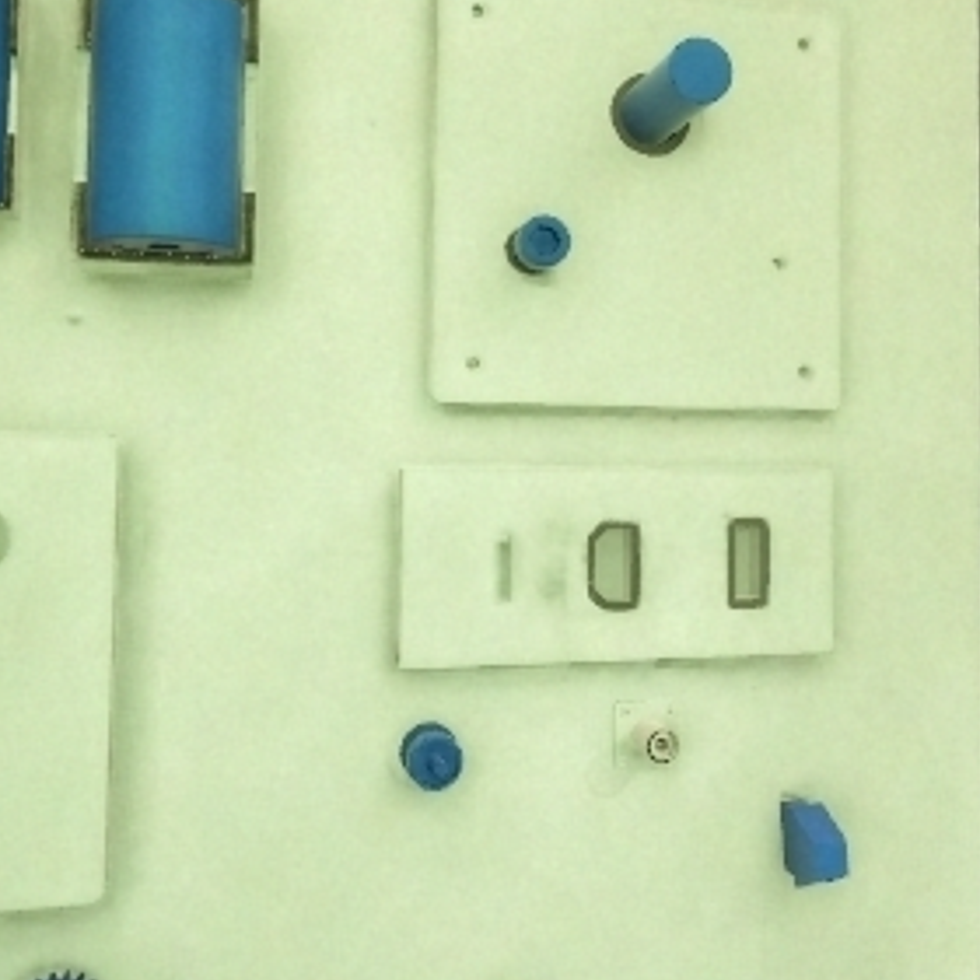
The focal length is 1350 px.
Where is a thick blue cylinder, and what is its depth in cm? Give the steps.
Location: (166, 162)
Opposite edges: (91, 115), (240, 120)
Apparent size = sqrt((240 - 91)^2 + (120 - 115)^2) = 149 px
Real size ≈ 3.2 cm
Distance = focal length * real size / apparent size = 1350 * 3.2 / 149 = 29.0 cm
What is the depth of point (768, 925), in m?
0.363
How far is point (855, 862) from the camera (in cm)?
37.1
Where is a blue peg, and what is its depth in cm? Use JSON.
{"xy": [673, 89], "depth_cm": 31.6}
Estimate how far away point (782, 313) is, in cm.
36.4
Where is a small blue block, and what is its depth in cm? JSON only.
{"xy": [817, 859], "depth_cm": 34.1}
